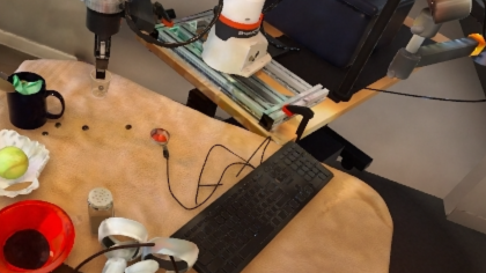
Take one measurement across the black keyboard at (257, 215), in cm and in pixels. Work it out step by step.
Real size ≈ 13.3 cm
Opposite edges: (230, 188), (276, 234)
Size in the image = √((276 - 230)² + (234 - 188)²) = 65 px
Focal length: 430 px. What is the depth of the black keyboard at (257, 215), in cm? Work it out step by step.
Depth = focal length · real size / size in the image = 430 · 13.3 / 65 = 88.0 cm
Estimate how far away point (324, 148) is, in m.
1.983
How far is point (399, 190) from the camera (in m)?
2.252
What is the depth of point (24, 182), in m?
0.836
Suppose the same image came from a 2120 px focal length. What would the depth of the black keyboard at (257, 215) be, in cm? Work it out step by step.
Depth = focal length · real size / size in the image = 2120 · 13.3 / 65 = 433.8 cm
